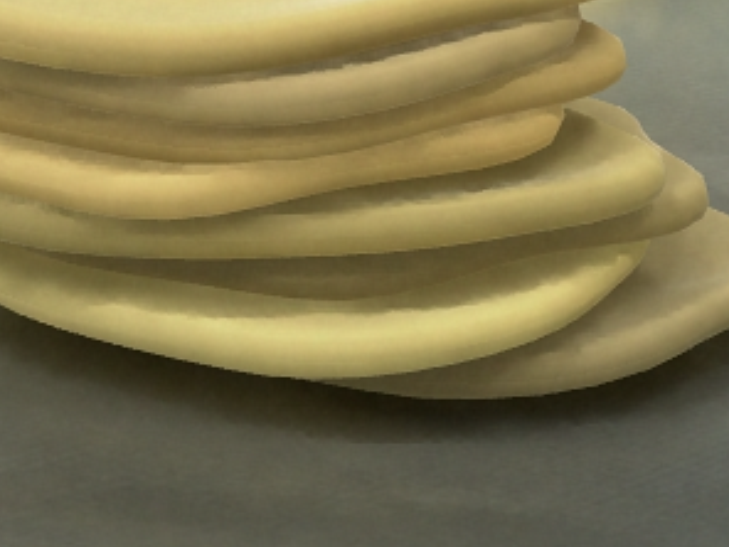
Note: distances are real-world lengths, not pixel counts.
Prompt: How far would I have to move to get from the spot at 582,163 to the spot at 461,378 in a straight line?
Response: approx. 28 mm

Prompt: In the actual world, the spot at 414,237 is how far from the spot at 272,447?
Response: approx. 25 mm

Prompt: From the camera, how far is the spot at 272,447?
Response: approx. 391 mm

